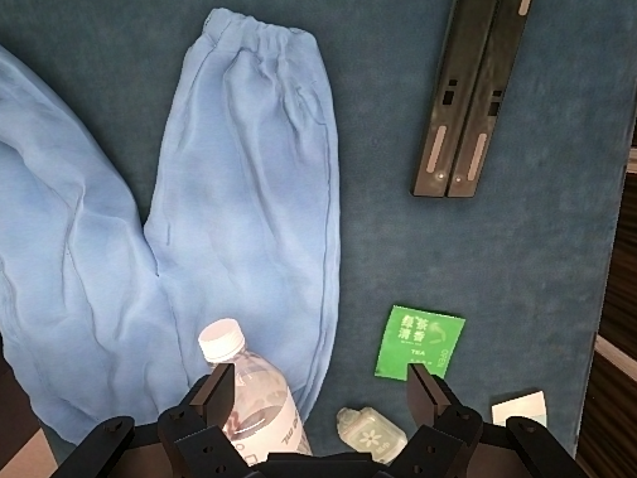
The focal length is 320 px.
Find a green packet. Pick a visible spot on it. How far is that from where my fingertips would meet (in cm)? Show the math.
Where the fingertips would meet: pixel (321, 376), depth ~ 16.1 cm
Green packet: pixel (429, 336), depth ~ 36.5 cm
Forward = object depth - fingertip depth = 36.5 - 16.1 = 20.4 cm
Right of the fingertips ~ 12.4 cm
Down from the fingertips ~ 5.1 cm
Total distance = sqrt(forward**2 + right**2 + down**2) = sqrt(20.4**2 + 12.4**2 + 5.1**2) = 24.4 cm
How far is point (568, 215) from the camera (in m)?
0.34
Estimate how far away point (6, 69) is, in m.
0.26
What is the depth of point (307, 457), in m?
0.09
